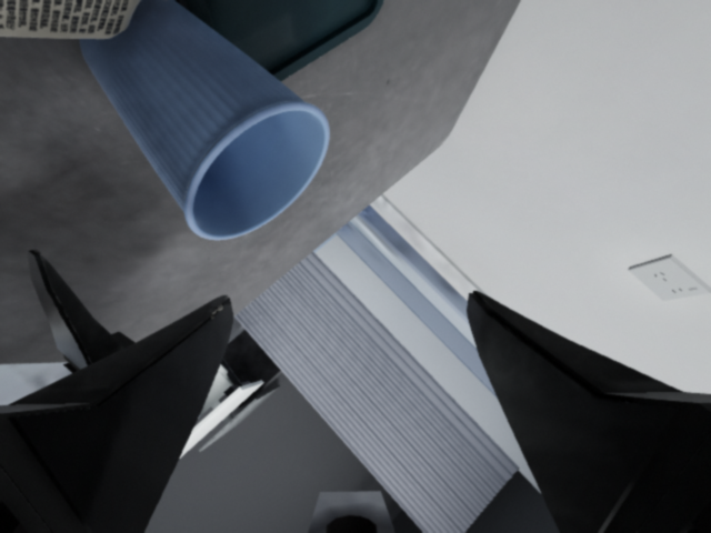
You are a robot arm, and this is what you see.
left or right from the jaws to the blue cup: left
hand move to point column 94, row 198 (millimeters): left by 180, up by 7, forward by 133
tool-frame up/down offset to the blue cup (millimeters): up by 66
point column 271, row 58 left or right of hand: left
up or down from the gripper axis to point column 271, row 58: up
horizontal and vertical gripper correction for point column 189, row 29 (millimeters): left by 71, up by 97
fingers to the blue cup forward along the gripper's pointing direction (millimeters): 39
